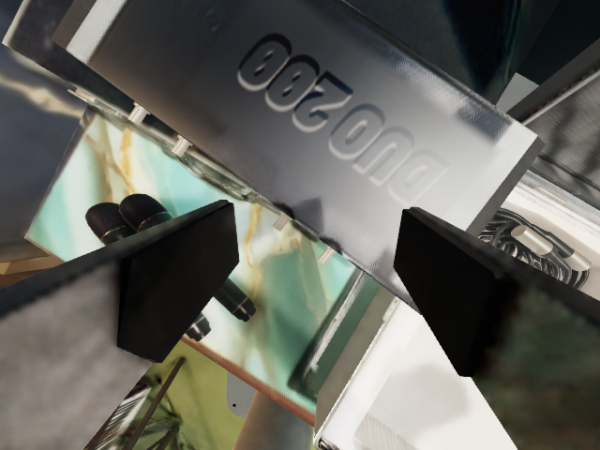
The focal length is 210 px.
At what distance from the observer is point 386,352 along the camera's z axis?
24.9cm

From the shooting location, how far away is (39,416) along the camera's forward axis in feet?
0.115

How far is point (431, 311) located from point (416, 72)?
20.6 cm

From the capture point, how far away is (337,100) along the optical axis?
7.27 inches

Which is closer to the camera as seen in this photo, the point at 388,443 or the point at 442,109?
the point at 442,109

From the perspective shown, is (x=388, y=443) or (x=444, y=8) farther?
(x=388, y=443)

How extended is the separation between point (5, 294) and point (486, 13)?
0.367m

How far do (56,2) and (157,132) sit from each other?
18.7cm

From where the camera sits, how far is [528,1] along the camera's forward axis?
19.0 cm

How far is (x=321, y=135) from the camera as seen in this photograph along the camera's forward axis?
18.8cm

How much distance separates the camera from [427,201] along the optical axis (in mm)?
174

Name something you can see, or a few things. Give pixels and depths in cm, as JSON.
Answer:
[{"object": "dark stand", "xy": [130, 445], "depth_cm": 94.6}]

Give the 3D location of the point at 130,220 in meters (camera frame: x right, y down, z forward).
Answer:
(-0.228, -0.007, 0.325)

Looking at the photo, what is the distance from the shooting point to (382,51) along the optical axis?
17.8cm

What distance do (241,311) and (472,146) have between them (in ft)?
1.109

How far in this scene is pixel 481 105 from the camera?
16.5 cm

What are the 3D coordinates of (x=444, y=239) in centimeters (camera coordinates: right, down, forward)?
(4.1, 0.4, 5.4)
